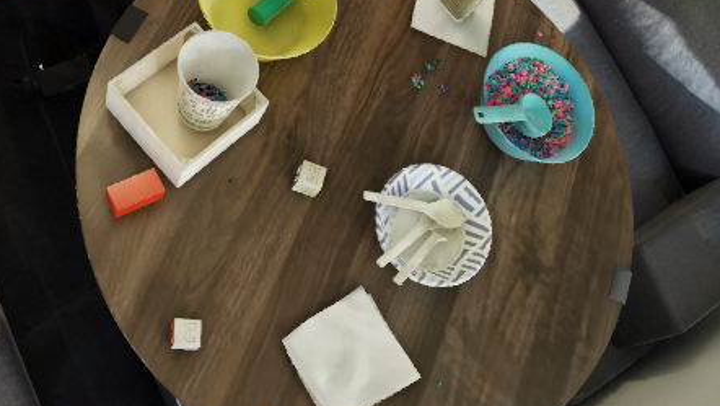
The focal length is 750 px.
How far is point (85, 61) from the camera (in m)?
1.86
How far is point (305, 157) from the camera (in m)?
0.91
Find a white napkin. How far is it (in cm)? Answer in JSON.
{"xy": [466, 33], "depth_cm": 106.5}
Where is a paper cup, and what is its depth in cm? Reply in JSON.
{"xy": [237, 80], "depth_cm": 86.1}
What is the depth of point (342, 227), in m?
0.89
